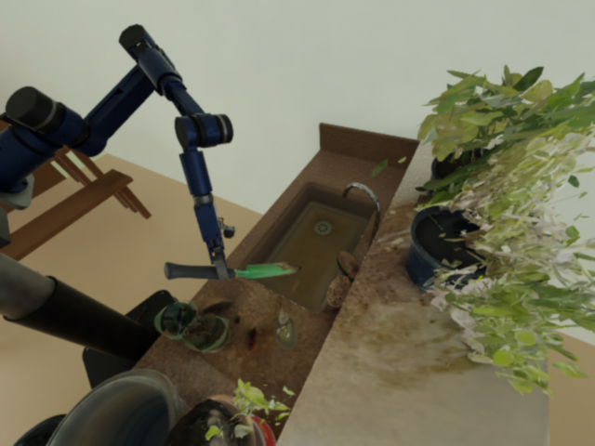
1. Please report the distance between the lens and pixel column 124, row 400.
55.0 centimetres
2. How far into the scene is the clear soap pump bottle at column 288, row 331, counting from the camera?
64.6 centimetres
3. What is the depth value of the metal tap at column 345, row 191?
81.7 centimetres
4. Judging by depth only, is pixel column 453, row 101 nearer to the viewer than the green cut bottle planter at column 185, row 315? Reply YES or NO.
YES
5. Camera distance of the potted plant at column 482, row 119?
51.1 centimetres
6. Please report the distance between the lens and the green hand trowel at column 288, row 268.
66.9 centimetres
7. Please compute the straight-line distance between the green cut bottle planter at column 185, row 315 and the green hand trowel at column 288, row 268.
31.7 centimetres
8. What distance separates pixel column 32, row 111 from the camera?
52.1 centimetres
